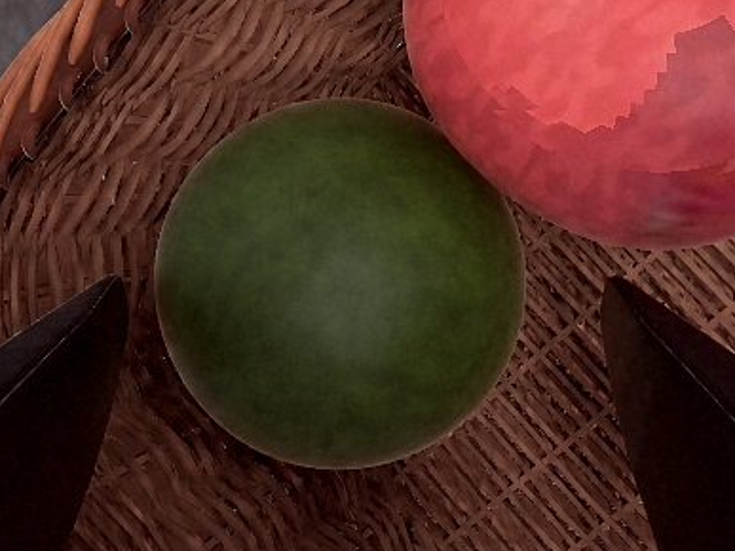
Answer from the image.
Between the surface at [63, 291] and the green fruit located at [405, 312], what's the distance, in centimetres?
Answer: approx. 7.7 cm
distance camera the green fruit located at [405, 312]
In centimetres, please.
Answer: approx. 11.6 cm
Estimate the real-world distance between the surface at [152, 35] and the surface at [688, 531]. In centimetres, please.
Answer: approx. 11.2 cm
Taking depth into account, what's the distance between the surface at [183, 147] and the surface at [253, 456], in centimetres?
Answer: approx. 6.5 cm
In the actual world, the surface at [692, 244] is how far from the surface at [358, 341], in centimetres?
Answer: approx. 4.8 cm
